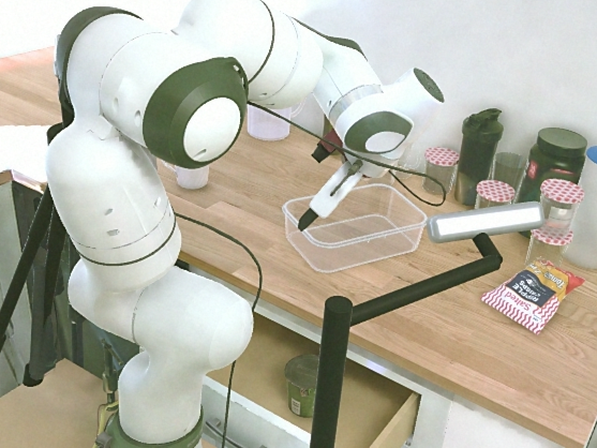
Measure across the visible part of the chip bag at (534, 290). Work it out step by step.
Actual size ≈ 10.1 cm
Opposite edges: (516, 274), (556, 309)
Size in pixels = √((556 − 516)² + (309 − 274)²) = 53 px
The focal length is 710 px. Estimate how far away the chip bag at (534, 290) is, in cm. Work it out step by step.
Depth = focal length × actual size ÷ size in pixels = 710 × 10.1 ÷ 53 = 135.3 cm
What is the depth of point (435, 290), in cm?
64.7
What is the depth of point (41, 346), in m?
1.199
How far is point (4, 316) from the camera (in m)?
1.245
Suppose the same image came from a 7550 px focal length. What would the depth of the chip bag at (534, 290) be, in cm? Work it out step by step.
Depth = focal length × actual size ÷ size in pixels = 7550 × 10.1 ÷ 53 = 1438.8 cm
